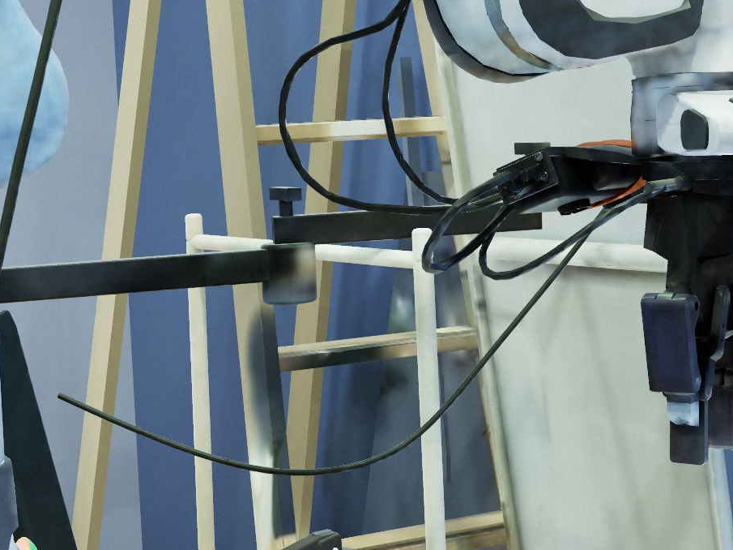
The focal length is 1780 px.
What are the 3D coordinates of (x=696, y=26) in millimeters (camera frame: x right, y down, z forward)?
(186, -140, 1001)

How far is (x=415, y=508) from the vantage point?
2878 millimetres

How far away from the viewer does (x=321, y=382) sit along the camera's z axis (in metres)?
3.046

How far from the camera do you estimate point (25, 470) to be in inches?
48.14

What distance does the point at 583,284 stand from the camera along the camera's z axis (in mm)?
2011

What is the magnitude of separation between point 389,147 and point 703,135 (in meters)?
1.902

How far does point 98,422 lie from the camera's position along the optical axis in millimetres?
2890

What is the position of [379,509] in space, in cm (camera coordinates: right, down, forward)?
(2.2, 39.3, 299.6)

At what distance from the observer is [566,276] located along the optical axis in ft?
6.693

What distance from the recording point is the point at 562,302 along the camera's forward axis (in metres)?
2.057

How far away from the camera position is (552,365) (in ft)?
6.888

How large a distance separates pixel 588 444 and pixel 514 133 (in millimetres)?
371

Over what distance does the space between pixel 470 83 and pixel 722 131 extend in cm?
120.8

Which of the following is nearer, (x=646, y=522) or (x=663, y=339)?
(x=663, y=339)

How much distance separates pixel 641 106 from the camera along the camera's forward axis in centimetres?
103.8

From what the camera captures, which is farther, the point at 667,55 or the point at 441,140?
the point at 441,140

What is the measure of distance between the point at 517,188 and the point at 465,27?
0.379 feet

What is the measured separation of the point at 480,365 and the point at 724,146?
1.439 feet

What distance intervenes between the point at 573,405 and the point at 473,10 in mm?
1090

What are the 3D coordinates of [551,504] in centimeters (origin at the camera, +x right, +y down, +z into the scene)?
(22.4, 27.7, 215.4)

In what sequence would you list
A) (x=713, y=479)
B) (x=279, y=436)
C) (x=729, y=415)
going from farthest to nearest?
(x=279, y=436), (x=713, y=479), (x=729, y=415)

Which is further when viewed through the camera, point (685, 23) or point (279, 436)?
point (279, 436)

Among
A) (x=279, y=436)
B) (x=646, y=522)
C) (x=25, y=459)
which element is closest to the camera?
(x=25, y=459)
